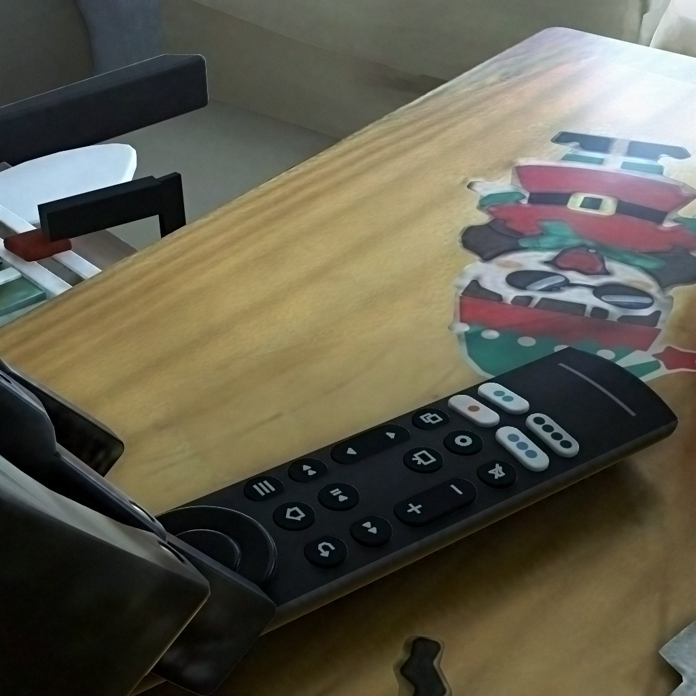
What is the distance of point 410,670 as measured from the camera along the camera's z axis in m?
0.268

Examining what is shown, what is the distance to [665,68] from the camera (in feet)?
1.789

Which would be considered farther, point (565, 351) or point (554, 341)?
point (554, 341)

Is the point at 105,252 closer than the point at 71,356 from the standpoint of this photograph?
No

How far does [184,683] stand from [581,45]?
0.392 m

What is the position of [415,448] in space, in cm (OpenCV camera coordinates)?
(1.5, 2.2, 30.1)

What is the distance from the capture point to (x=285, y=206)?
0.439 meters

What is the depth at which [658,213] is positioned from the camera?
0.437 m

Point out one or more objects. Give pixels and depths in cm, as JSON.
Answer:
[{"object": "black remote control", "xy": [336, 525], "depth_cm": 28.0}]

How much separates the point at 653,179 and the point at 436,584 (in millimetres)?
216

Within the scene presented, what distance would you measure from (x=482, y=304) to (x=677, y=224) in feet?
0.270

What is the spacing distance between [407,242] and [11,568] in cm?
26.9

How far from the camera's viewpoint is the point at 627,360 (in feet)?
1.193

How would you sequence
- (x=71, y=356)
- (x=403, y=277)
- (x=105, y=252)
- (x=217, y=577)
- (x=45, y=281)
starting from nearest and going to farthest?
(x=217, y=577), (x=71, y=356), (x=403, y=277), (x=45, y=281), (x=105, y=252)

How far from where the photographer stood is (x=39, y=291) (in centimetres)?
83.2

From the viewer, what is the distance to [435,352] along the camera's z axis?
0.367 m

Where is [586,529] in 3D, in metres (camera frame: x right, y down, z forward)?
(0.053, 0.040, 0.305)

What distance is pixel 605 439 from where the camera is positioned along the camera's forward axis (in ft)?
1.012
